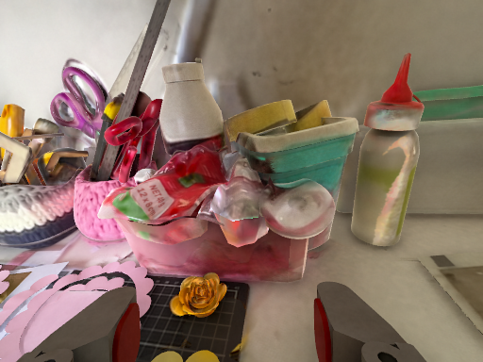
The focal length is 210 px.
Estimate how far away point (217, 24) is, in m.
0.254
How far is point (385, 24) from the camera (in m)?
0.230
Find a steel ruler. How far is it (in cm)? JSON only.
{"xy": [143, 56], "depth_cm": 22.5}
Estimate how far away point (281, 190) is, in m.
0.170
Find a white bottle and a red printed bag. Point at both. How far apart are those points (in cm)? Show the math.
White bottle: pixel (191, 128), depth ~ 19.9 cm
Red printed bag: pixel (185, 187), depth ~ 18.6 cm
Gap across the image ~ 5.4 cm
Depth gap = 19.9 - 18.6 = 1.3 cm
Straight-line distance = sqrt(gap across the image**2 + depth gap**2) = sqrt(5.4**2 + 1.3**2) = 5.6 cm
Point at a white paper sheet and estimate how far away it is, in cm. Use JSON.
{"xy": [54, 269], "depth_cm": 23.9}
